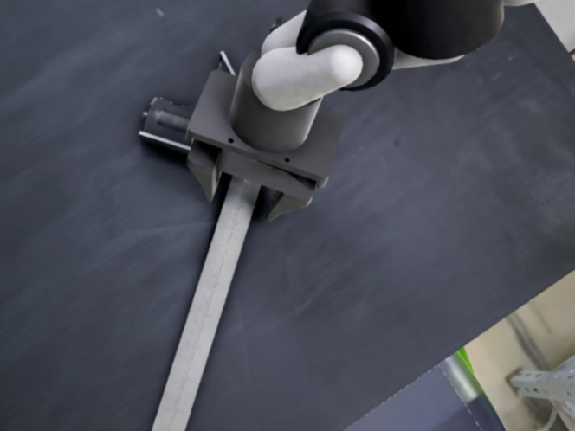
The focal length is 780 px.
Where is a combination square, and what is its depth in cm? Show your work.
Position in the image: (212, 282)
Opposite edges: (188, 314), (218, 324)
Apparent size = sqrt((218 - 188)^2 + (324 - 314)^2) = 32 px
Physical size ≈ 2.5 cm
Depth = focal length * physical size / apparent size = 780 * 2.5 / 32 = 60.9 cm
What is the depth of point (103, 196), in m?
0.633
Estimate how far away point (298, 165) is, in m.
0.528
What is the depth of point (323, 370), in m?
0.621
